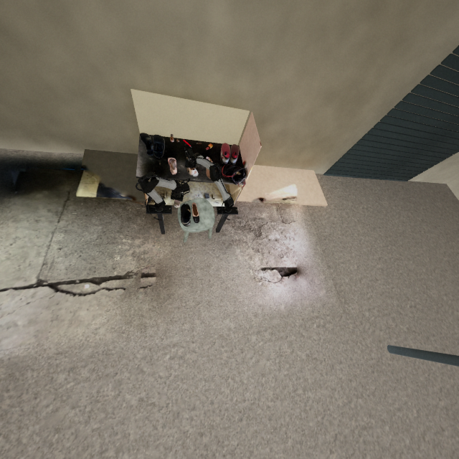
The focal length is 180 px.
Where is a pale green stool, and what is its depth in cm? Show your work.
Position in the image: (208, 218)
Edge pixels: (178, 222), (215, 216)
Span in the image = √((215 - 178)² + (222 - 216)²) = 37 px
Physical span ≈ 36.9 cm
Depth = focal length × physical span / span in the image = 180 × 36.9 / 37 = 179.5 cm
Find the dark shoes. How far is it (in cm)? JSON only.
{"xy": [160, 147], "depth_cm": 184.8}
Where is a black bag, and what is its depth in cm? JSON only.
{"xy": [237, 178], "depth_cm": 191.8}
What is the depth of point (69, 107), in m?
1.733
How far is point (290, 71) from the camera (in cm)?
169.6
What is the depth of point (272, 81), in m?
1.755
